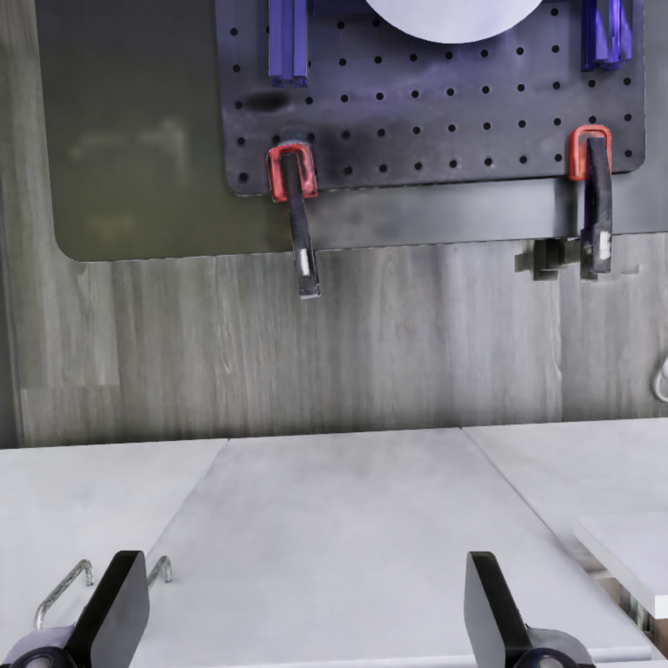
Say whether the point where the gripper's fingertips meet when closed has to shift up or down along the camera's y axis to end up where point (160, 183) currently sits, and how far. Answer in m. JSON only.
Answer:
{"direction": "up", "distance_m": 0.176}

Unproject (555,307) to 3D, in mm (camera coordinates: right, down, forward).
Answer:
(456, -55, 1256)

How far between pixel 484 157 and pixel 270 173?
155mm

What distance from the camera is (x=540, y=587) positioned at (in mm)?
554

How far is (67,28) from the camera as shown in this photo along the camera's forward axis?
0.45 metres

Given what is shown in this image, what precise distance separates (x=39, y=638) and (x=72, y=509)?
763 mm

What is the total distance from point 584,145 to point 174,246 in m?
0.31

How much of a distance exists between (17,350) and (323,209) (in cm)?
104.4

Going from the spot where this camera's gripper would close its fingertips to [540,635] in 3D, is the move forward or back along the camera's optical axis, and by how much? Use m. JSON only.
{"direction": "back", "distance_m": 0.044}

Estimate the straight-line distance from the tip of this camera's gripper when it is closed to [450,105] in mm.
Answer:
359

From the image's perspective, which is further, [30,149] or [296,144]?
[30,149]

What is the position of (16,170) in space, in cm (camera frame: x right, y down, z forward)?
(-64.2, -33.0, 123.5)

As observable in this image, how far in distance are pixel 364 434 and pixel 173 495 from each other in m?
0.41

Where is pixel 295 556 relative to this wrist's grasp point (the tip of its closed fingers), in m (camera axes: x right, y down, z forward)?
(-0.033, 0.172, 0.468)

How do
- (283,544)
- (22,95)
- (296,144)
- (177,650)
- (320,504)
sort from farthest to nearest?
(22,95), (320,504), (283,544), (177,650), (296,144)

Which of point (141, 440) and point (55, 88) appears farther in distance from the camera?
point (141, 440)

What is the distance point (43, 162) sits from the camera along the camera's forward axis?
123.3cm

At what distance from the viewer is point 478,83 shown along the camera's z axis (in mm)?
437

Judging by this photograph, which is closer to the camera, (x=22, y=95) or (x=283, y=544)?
(x=283, y=544)

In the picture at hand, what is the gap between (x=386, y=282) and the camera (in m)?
1.25

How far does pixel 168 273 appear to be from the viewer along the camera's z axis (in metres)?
1.25

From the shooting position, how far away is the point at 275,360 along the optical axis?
4.150ft

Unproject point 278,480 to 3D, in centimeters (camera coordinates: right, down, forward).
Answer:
(-8.2, 21.7, 90.2)

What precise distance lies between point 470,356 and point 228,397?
510 mm

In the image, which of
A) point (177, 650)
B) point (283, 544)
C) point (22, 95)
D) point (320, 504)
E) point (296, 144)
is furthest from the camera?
point (22, 95)

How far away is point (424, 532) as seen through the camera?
2.257ft

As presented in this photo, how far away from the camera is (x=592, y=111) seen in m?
0.44
